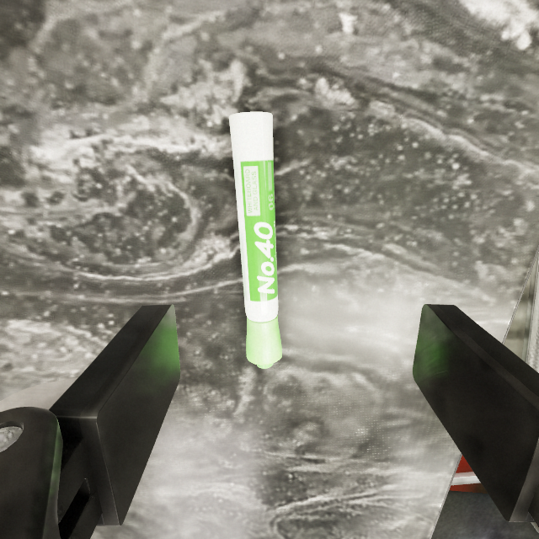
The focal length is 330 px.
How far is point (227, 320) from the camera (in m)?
0.180
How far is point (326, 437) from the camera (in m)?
0.205
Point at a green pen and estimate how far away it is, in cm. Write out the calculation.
Position in the image: (257, 268)
Endpoints: (250, 112), (256, 321)
Size in the image = sqrt((256 - 250)**2 + (321 - 112)**2) = 209 px
True size ~ 9.1 cm
Distance = focal length * true size / size in the image = 330 * 9.1 / 209 = 14.4 cm
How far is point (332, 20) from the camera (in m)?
0.138
